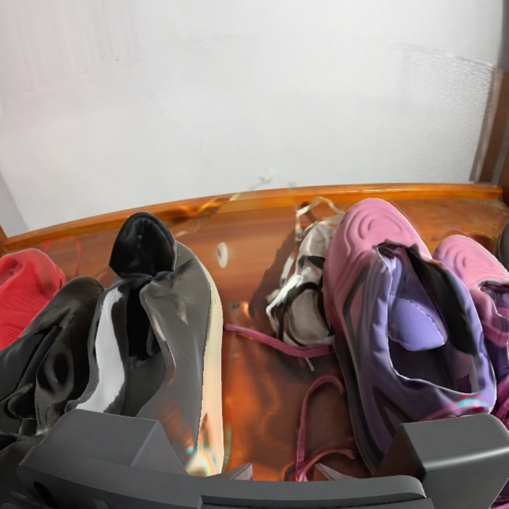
Q: In gripper coordinates, how is the pink purple sneaker seen at (380, 244) offset from the fingertips? Reply in plain English.
A: 8.6 centimeters to the right, 7.6 centimeters up and 18.0 centimeters forward from the fingertips.
Q: how much further does the gripper need to advance to be level with the shoe seen at (291, 319)
Tell me briefly.
A: 18.9 centimeters more.
Q: Please estimate how far the spot at pixel (304, 368) lies ahead of the gripper tips along its pointing axis. Tell me briefly.
A: 14.8 centimeters.
Q: Which way is the shoe seen at (291, 319) from the fingertips, left or right, and how far? Tell me briefly.
A: 0.5 centimeters to the right.
Q: Find the left/right offset of the spot at pixel (123, 293) relative to the tips of the gripper. Answer in a sentence.
A: I'd say 17.6 centimeters to the left.
Q: The spot at pixel (123, 293): does the gripper go up or down in its camera picture to point straight at it? Tell me briefly.
A: Up, in the image.
Q: How far must I push the gripper forward so the fingertips line up with the spot at pixel (123, 293)? Tell me briefly.
A: 19.7 centimeters forward.
Q: Is the robot's tool lined up with the spot at pixel (304, 368), allowing 2 centimeters of error?
A: Nope
